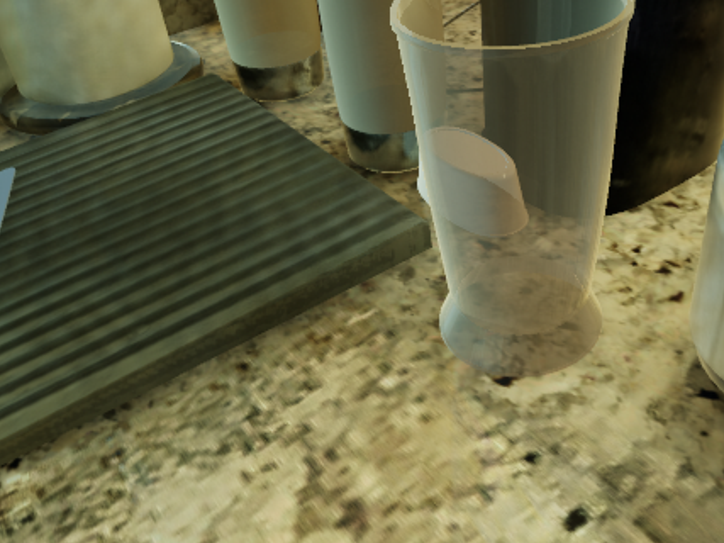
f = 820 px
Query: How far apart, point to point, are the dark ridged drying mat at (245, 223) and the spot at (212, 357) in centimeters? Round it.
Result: 11
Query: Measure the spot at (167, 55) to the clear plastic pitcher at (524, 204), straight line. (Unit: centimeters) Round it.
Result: 50
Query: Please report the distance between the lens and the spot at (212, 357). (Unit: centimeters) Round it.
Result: 46
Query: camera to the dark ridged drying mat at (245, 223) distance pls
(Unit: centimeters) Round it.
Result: 53
